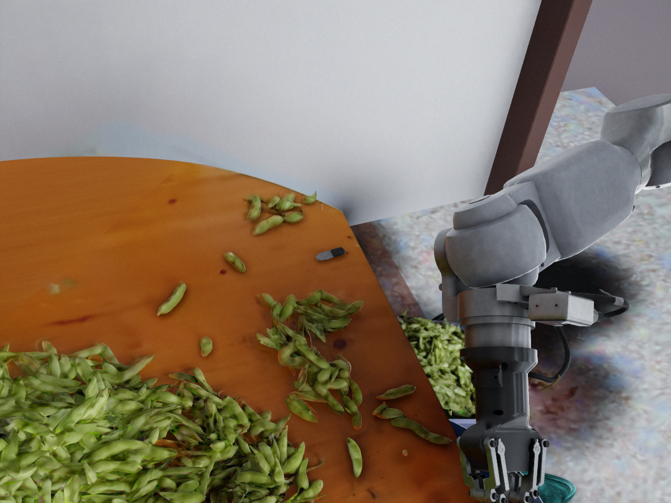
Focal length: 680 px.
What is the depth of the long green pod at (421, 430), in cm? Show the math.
True span ≈ 6.5 cm
Endpoints: (392, 418), (448, 442)
Span in pixels = √((448 − 392)² + (442 − 418)²) = 61 px
Distance from the camera = focal length × true span ÷ span in pixels = 680 × 6.5 ÷ 61 = 72.5 cm
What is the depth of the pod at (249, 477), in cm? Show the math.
True span ≈ 3.7 cm
Endpoints: (235, 476), (273, 481)
Span in pixels = √((273 − 235)² + (481 − 476)²) = 38 px
Distance from the camera = focal length × true span ÷ span in pixels = 680 × 3.7 ÷ 38 = 66.2 cm
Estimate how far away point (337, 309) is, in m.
0.85
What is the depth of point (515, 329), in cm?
62.9
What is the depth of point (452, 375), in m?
1.45
